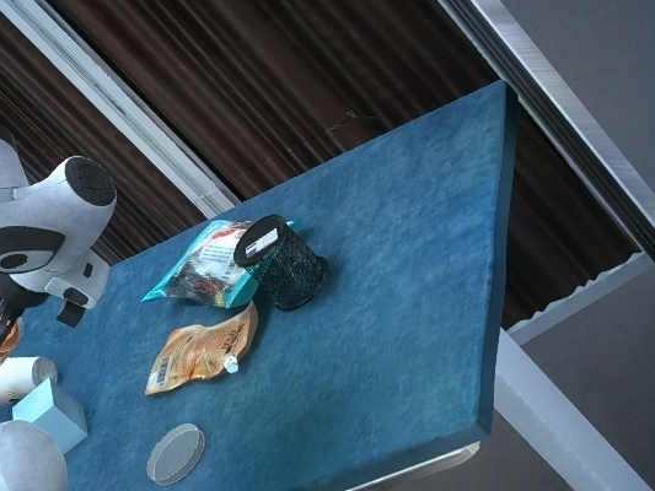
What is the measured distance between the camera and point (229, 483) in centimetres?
198.3

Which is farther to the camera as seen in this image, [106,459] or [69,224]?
[106,459]

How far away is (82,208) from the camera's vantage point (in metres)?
1.891

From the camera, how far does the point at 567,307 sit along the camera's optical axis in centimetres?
278.2

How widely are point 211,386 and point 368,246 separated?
10.58 inches

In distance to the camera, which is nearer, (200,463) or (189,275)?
(200,463)

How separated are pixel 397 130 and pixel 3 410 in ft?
2.381

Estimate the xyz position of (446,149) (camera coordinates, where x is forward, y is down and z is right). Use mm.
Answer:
(2161, -124, 154)

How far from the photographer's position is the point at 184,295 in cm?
230.4

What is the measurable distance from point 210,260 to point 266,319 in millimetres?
153

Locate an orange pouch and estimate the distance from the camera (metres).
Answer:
(202, 356), 2.176 metres

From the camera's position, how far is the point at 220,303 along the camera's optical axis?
2.215m

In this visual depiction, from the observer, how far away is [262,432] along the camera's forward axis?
2007 millimetres

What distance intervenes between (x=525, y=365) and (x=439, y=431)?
0.409 meters

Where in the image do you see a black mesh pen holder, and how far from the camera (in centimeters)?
(274, 225), 212.5 centimeters

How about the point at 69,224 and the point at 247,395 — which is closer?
the point at 69,224

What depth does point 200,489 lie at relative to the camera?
6.600 ft

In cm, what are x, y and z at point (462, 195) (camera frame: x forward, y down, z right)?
(206.7, -6.1, 16.7)

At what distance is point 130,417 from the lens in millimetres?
2224
